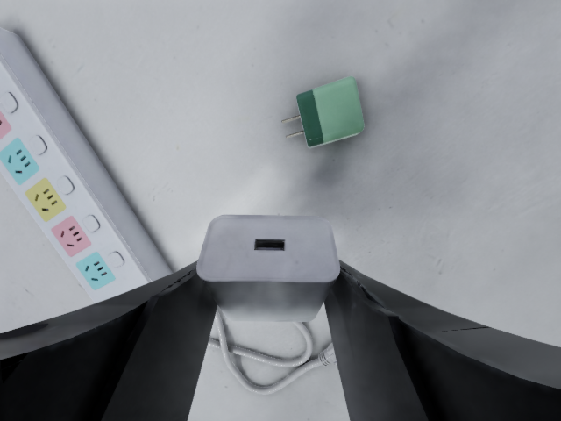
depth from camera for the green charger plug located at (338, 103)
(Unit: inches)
I'd say 6.0in.
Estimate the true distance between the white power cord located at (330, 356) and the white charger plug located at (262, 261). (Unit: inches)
It comes to 7.8in.
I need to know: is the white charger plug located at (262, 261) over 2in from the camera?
yes
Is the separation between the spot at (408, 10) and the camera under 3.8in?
no
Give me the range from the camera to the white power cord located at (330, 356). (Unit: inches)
The camera is 8.4in from the white power cord located at (330, 356).
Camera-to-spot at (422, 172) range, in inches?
Depth: 7.1in.
